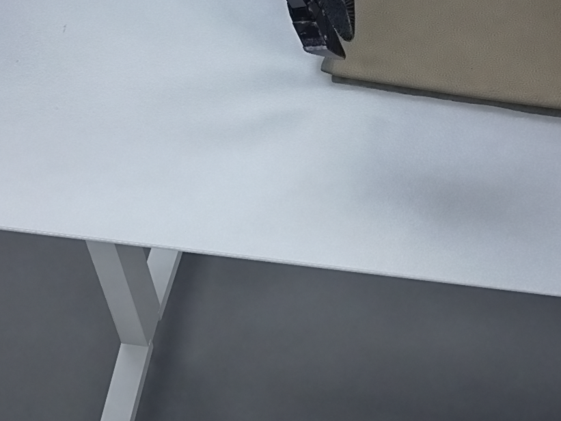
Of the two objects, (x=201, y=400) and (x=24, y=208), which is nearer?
(x=24, y=208)

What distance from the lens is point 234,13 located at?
1.916 meters

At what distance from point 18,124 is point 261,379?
0.817 m

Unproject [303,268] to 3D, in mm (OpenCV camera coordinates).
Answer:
(34, 88, 2659)

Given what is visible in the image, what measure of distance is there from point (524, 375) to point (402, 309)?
20.8cm

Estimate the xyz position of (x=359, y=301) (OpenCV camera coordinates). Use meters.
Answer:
(0.118, 0.135, 2.617)

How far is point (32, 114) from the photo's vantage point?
1.865 m

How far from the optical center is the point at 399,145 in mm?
1791

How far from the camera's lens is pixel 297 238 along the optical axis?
173.9 cm

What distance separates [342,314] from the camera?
2608 mm

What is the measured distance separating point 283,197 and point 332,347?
840 millimetres

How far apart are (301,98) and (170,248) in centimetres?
22.2

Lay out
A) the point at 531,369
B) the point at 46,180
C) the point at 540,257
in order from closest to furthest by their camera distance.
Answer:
the point at 540,257, the point at 46,180, the point at 531,369

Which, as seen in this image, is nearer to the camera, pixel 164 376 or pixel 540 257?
pixel 540 257

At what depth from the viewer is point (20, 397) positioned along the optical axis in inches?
101.72

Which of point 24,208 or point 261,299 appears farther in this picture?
point 261,299

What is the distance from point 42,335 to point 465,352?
63.3cm

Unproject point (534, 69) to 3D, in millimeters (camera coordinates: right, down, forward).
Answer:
(261, -145, 1801)

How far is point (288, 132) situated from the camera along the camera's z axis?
5.954 feet

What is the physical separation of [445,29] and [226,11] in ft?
0.806

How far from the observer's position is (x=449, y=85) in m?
1.805

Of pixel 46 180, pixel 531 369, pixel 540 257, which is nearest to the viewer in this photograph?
pixel 540 257

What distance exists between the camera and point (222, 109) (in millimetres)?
1842
